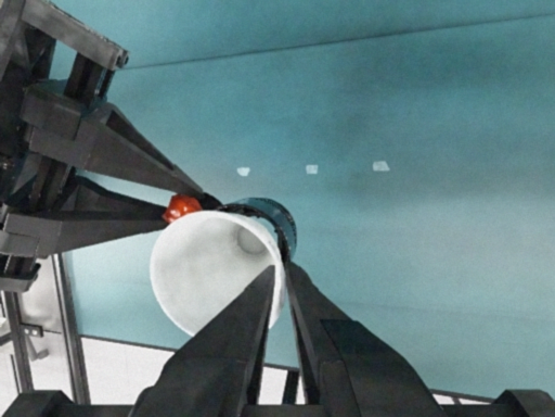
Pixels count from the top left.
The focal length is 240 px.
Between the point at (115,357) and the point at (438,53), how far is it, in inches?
77.9 inches
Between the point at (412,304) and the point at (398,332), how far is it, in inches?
1.9 inches
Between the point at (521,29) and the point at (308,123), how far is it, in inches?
9.7 inches
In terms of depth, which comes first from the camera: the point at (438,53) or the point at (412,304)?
the point at (438,53)
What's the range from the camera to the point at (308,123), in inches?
12.4 inches
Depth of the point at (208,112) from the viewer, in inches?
13.4 inches
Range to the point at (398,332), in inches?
13.1 inches
